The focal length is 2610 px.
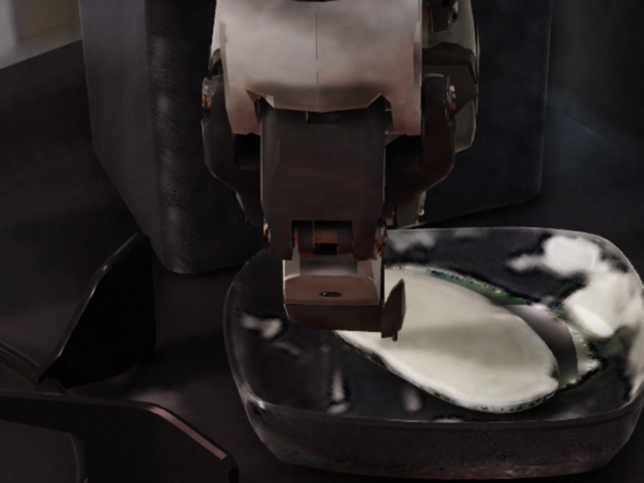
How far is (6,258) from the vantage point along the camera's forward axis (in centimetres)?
66.0

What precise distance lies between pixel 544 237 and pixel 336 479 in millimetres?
86

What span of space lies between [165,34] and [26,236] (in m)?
0.083

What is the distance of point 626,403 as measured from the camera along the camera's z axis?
0.581 meters

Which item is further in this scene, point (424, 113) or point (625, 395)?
point (625, 395)

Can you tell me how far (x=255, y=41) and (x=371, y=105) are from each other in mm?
31

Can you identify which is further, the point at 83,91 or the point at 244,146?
the point at 83,91

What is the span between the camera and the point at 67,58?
0.721 meters

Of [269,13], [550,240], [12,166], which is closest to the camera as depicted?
[269,13]

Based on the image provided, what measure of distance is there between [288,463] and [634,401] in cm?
7.9

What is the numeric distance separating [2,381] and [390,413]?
9.6cm

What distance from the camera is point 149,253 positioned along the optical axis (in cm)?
61.0

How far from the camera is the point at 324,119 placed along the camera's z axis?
19.97 inches

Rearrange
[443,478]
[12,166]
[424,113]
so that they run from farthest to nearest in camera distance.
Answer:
[12,166] → [443,478] → [424,113]

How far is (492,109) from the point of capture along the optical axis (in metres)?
0.656

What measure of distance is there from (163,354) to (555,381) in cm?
9.8

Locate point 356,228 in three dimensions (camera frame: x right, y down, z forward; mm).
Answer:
(7, -2, 505)

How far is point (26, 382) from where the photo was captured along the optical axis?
0.615 meters

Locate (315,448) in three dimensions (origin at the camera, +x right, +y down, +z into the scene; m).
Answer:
(-0.001, 0.045, 0.574)

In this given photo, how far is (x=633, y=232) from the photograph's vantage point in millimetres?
666

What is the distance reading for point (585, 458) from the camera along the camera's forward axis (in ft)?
1.880

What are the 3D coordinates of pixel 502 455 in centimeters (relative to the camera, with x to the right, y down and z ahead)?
(3.9, 4.7, 56.9)

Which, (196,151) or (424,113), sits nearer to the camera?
(424,113)
